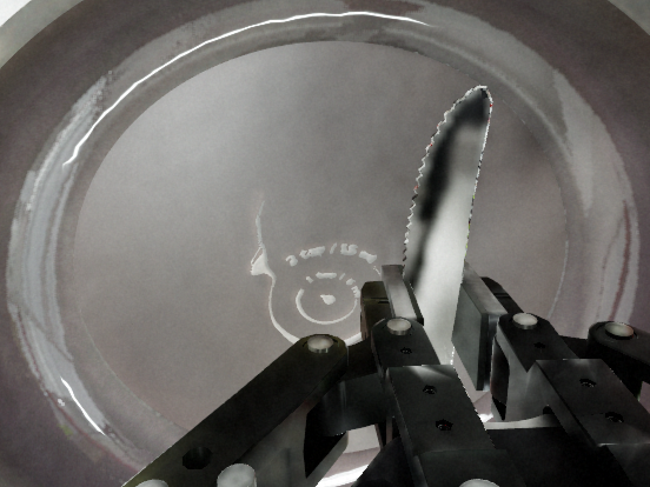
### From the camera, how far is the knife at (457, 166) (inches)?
5.0 in

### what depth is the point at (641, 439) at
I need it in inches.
3.2 in

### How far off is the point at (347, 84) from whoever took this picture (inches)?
8.2 in

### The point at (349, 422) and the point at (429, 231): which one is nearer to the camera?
The point at (349, 422)

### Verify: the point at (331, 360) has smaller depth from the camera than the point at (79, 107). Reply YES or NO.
YES

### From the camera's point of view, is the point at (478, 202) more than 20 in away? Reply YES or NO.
NO

